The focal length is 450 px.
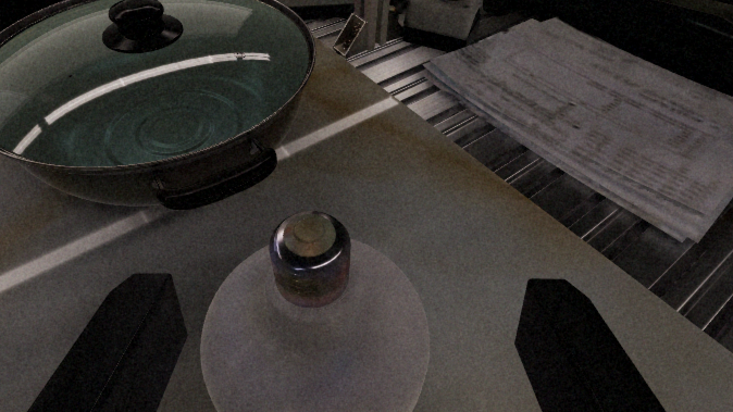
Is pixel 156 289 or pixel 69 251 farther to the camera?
pixel 69 251

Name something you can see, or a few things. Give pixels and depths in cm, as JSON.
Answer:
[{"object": "white light bulb", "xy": [340, 334], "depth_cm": 15.8}, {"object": "stop switch", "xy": [443, 24], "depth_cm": 52.3}, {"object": "pot", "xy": [262, 159], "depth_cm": 29.1}]

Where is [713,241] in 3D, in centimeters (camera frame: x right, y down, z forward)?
(28.8, 3.0, 38.5)

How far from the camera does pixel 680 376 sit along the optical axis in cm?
29.7

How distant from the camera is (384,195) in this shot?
38.5cm

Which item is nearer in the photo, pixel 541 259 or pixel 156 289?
pixel 156 289

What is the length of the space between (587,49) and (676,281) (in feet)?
1.032

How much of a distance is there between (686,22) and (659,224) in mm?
358

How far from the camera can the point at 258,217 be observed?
362mm

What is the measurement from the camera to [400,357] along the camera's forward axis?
16.9cm

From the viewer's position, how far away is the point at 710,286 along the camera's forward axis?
1.133ft

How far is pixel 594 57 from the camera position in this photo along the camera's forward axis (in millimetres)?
535

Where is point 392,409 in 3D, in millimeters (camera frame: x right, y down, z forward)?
(9, 74, 164)

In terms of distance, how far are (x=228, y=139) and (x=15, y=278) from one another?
18.9 cm

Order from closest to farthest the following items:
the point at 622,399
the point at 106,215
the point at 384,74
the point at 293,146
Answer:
the point at 622,399 → the point at 106,215 → the point at 293,146 → the point at 384,74

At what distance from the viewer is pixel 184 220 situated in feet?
1.168

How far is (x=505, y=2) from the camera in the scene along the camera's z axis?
630 mm

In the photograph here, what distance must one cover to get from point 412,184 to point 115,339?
0.341 m
